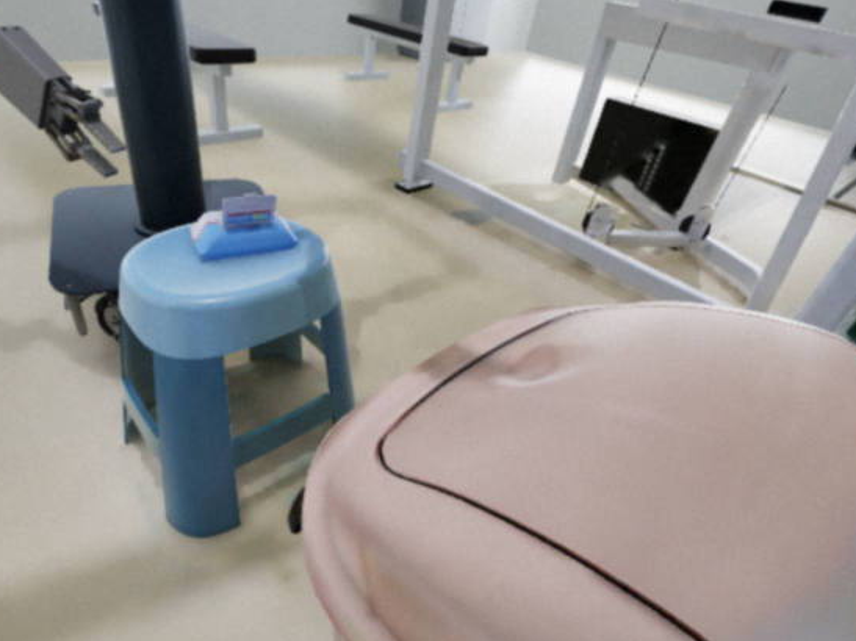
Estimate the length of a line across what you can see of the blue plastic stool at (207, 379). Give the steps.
Physical size ≈ 41.7 cm
Edge pixels: (120, 384), (352, 373)
Size in pixels = sqrt((352 - 120)^2 + (384 - 373)^2) = 232 px
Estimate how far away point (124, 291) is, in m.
0.746
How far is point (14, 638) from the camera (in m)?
0.728
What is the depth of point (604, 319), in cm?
53.5
